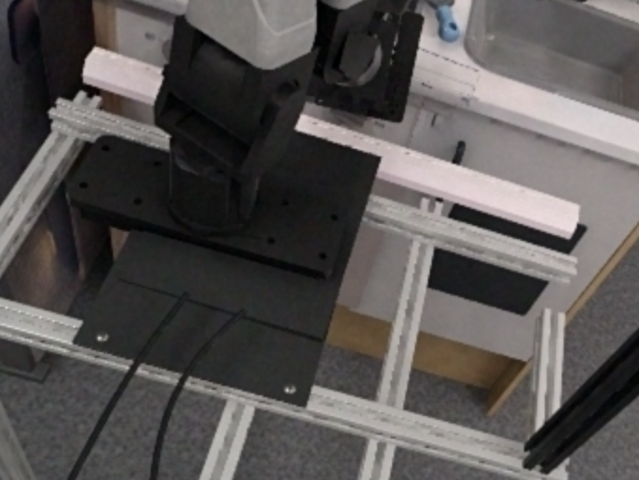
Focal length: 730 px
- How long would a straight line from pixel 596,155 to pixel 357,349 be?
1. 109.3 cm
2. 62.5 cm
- 2.
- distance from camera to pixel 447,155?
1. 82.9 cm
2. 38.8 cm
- 1.
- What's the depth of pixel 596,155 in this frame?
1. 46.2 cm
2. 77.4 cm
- 2.
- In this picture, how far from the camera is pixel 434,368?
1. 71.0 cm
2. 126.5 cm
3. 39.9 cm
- 2.
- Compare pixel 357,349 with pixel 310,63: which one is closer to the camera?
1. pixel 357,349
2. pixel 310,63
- 2.
